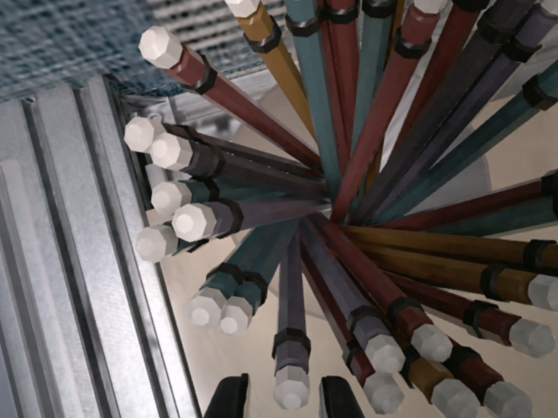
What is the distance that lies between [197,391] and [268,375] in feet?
0.129

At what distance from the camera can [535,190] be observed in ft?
0.361

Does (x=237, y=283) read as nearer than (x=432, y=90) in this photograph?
Yes

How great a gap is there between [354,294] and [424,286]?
0.072ft

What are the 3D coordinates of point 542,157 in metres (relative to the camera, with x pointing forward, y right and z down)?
(0.264, 0.151, -0.029)

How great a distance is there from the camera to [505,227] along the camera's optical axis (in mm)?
116

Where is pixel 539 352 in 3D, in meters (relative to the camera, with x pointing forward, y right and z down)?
(0.088, 0.050, 0.028)

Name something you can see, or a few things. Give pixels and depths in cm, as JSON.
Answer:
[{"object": "pen", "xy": [294, 362], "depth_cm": 9.1}]

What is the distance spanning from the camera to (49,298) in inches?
10.05

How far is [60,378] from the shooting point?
25.0cm

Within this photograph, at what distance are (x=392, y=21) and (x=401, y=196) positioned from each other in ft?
0.217

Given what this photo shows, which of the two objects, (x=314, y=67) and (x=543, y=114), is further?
(x=543, y=114)

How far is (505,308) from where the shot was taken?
0.253 m

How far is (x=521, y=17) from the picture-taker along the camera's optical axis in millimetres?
99

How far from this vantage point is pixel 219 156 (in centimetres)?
10.1

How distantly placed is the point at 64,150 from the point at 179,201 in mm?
205

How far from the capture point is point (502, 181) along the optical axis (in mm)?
262

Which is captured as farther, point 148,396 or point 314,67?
point 148,396
